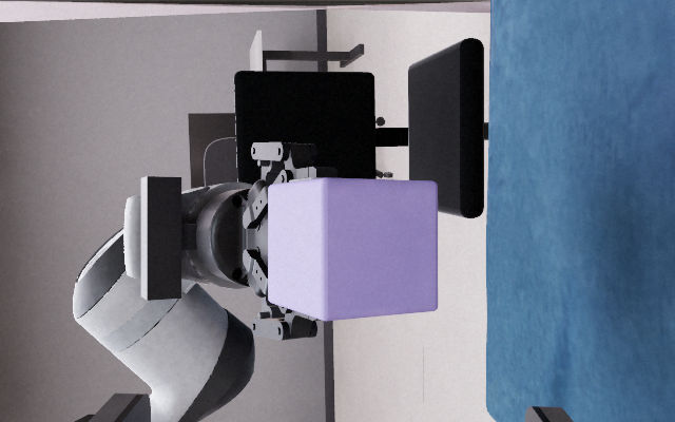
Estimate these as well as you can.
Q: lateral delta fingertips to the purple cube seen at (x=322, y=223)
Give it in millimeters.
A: It's 9 mm to the left.
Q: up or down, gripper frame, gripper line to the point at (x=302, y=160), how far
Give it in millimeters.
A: You need 57 mm up.
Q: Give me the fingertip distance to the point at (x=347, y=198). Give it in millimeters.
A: My estimate: 164 mm.
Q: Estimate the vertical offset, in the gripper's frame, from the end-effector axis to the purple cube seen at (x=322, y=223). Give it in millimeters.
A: That's 30 mm up, gripper frame.
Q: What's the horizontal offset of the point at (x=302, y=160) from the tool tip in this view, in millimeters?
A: Roughly 26 mm to the left for the point at (x=302, y=160).
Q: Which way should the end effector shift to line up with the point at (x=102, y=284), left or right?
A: I'm going with left.
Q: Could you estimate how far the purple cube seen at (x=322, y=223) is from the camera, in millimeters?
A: Estimated at 295 mm.
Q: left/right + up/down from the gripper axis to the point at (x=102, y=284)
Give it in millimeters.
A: The in-plane displacement from the gripper axis to the point at (x=102, y=284) amounts to 200 mm to the left and 48 mm down.
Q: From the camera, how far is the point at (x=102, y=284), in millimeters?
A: It's 511 mm away.
